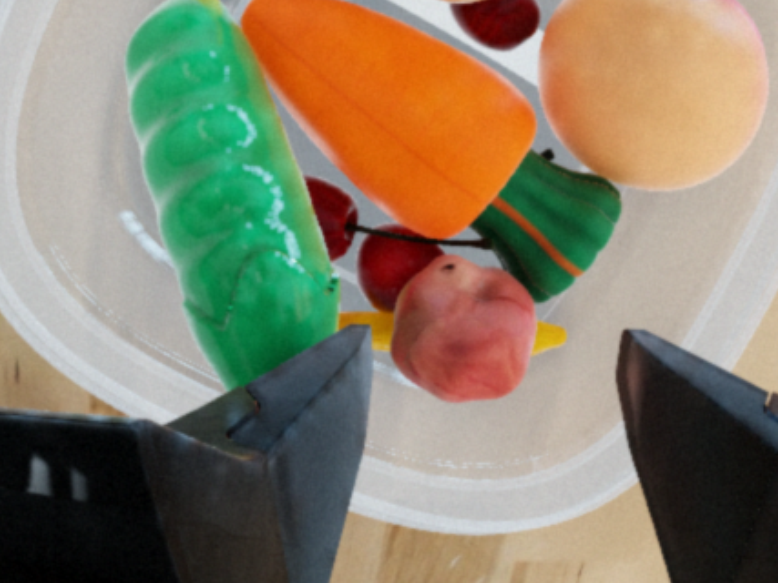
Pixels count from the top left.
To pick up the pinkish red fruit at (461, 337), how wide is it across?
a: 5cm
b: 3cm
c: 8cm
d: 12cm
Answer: b
